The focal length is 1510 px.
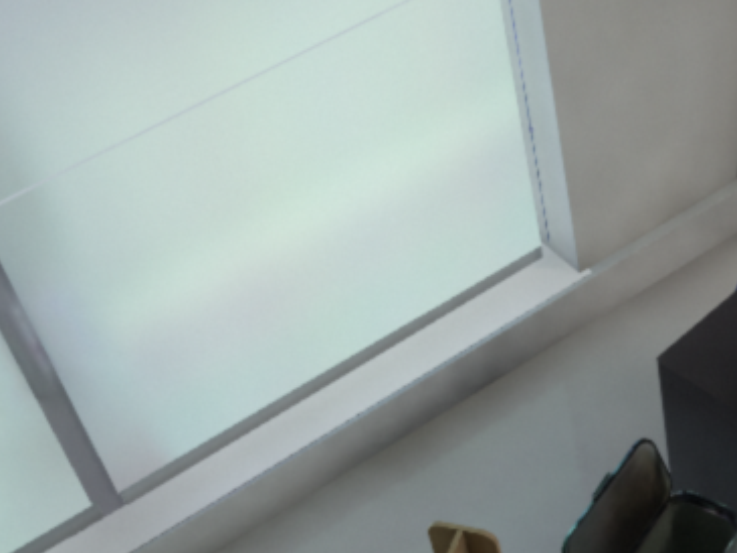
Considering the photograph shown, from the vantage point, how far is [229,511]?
2.436m

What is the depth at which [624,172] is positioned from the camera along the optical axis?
2548 millimetres

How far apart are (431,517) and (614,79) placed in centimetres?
76.6

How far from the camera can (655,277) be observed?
2.703m

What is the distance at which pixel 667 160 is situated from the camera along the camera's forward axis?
259.0cm

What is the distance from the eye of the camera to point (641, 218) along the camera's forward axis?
263.4cm

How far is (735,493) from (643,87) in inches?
27.58

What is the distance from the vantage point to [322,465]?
8.183 ft

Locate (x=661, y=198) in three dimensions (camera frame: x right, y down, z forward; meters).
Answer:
(0.516, -0.138, 2.635)

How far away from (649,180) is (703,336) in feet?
1.673

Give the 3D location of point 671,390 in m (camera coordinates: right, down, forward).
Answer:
(0.436, 0.165, 2.149)

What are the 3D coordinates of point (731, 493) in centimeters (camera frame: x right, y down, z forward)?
(53.3, 31.9, 217.8)

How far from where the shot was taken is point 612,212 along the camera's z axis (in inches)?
101.81

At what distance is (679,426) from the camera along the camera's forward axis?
219.0 centimetres

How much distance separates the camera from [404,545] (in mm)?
2399
